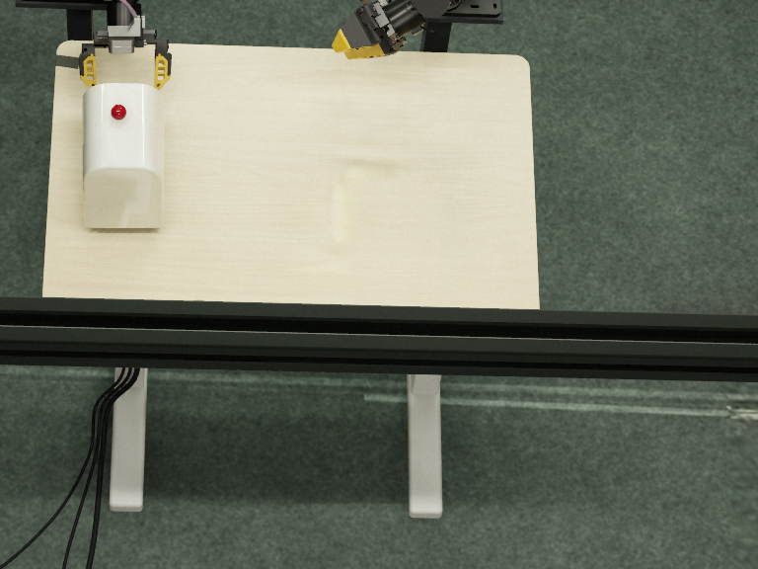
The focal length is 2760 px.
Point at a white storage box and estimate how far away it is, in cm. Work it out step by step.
Location: (131, 110)
Opposite edges: (122, 82), (122, 228)
Size in pixels = 228 - 82 = 146 px
Real size: about 24.1 cm
Distance = focal length * real size / size in pixels = 2760 * 24.1 / 146 = 455.6 cm
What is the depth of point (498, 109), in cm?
464.6
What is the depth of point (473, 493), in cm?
503.1
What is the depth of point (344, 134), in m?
4.599
